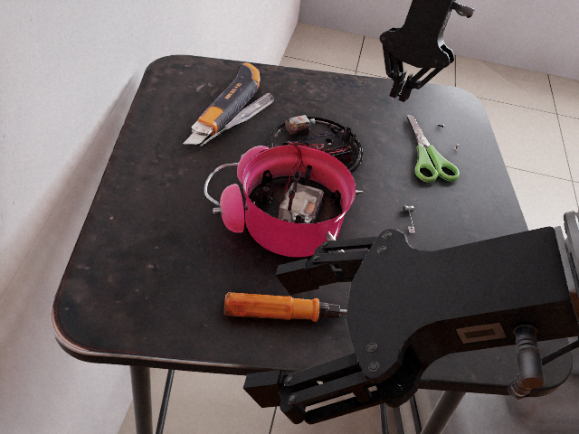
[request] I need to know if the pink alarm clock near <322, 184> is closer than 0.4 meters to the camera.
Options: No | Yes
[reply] No
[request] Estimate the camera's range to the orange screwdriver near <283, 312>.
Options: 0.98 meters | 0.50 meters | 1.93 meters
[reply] 0.50 meters
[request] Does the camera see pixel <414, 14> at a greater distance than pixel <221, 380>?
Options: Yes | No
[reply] No
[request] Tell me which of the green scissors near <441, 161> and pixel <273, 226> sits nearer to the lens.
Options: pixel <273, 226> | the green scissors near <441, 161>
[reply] pixel <273, 226>
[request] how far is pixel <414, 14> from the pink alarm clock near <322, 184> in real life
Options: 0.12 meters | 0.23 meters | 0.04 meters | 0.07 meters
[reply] 0.23 meters
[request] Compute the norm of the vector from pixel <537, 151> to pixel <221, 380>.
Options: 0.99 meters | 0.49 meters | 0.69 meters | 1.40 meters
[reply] 1.40 meters
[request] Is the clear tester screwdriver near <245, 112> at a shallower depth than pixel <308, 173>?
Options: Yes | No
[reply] No
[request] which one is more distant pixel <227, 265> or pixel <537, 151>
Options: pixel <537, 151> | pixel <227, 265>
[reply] pixel <537, 151>
